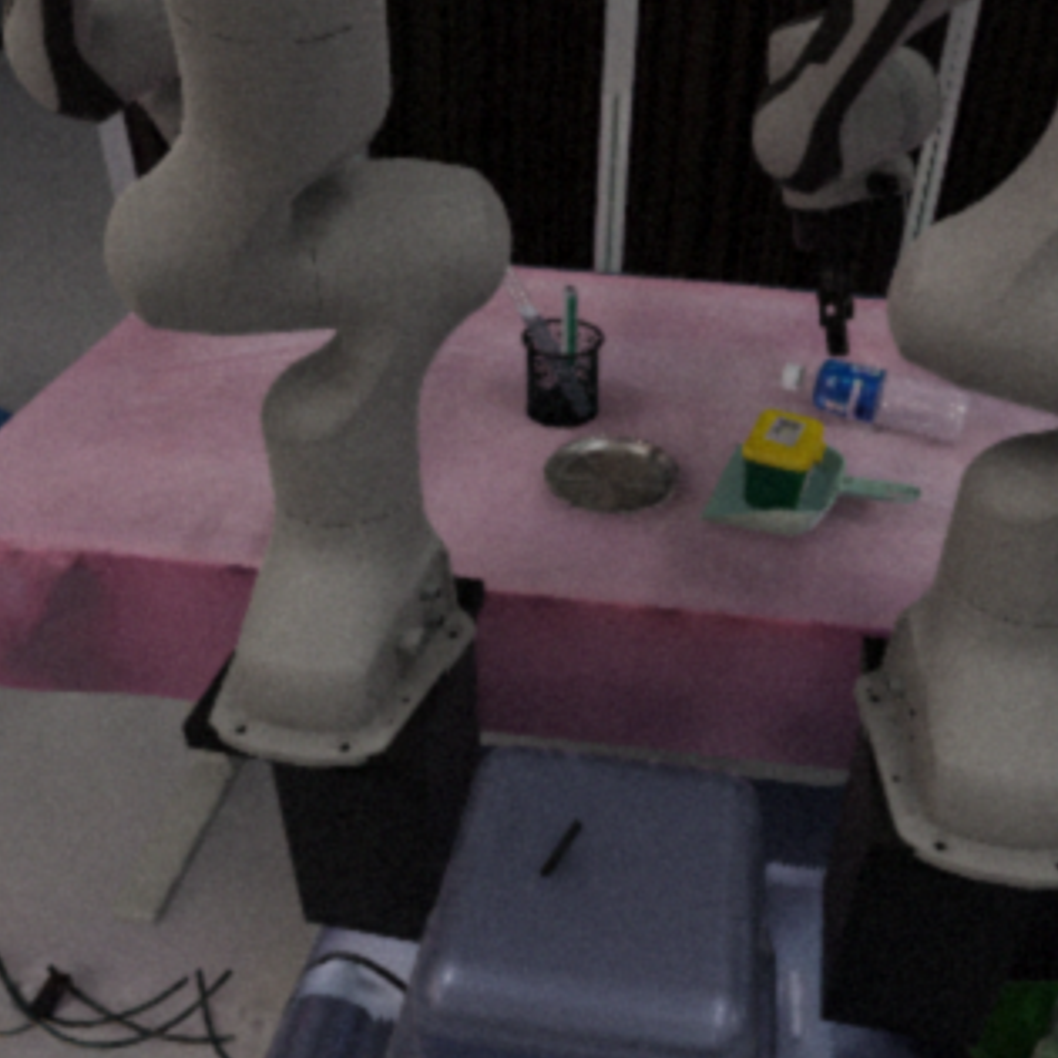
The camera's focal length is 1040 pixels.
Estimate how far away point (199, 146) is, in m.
0.578
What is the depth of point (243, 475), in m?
1.065
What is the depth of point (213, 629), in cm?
99.7
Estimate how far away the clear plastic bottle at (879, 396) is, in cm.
116.2
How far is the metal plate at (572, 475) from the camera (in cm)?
108.7
